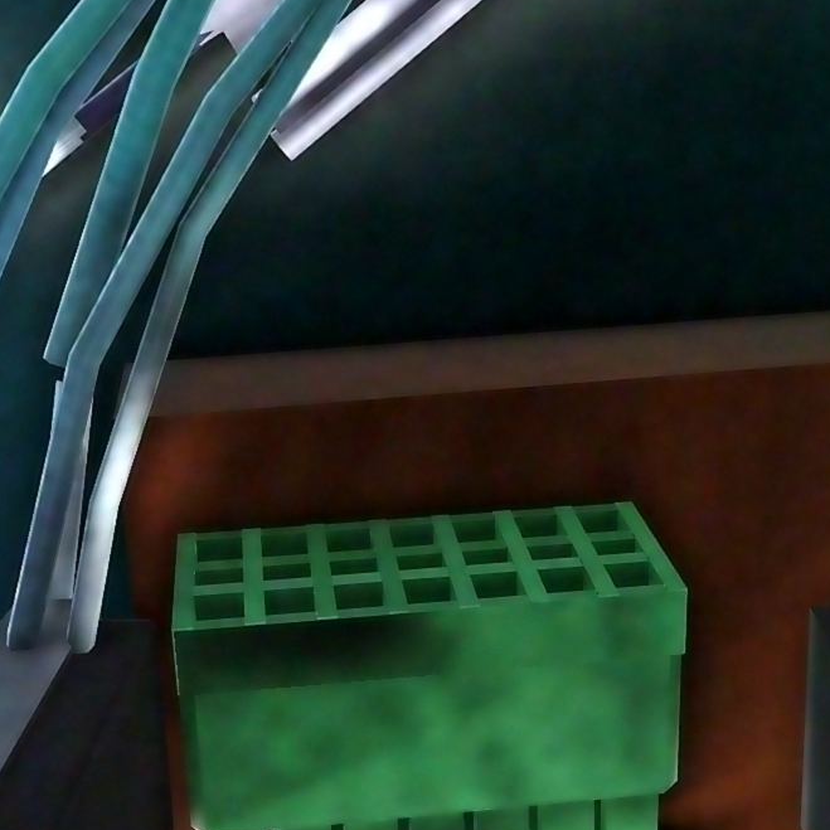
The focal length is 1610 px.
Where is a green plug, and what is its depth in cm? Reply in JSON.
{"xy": [360, 760], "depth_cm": 8.1}
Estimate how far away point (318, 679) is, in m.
0.079
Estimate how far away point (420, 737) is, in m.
0.081
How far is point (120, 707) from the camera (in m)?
0.071
